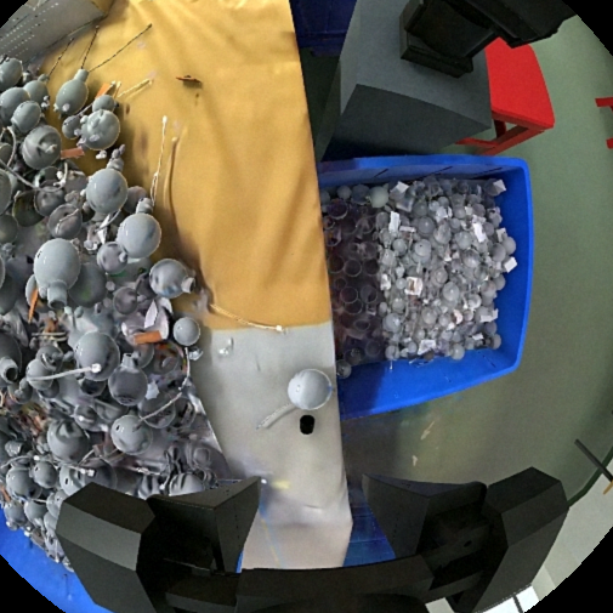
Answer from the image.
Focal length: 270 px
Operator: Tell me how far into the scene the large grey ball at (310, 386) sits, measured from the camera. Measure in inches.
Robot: 8.3 inches
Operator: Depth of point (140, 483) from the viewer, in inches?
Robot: 7.3 inches
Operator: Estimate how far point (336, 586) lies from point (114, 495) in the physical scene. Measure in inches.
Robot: 3.1 inches
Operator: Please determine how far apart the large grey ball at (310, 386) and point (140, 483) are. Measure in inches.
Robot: 7.6 inches
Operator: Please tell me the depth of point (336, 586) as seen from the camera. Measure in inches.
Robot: 1.6 inches
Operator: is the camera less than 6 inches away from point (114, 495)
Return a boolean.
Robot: true
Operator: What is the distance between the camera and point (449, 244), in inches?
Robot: 16.2 inches
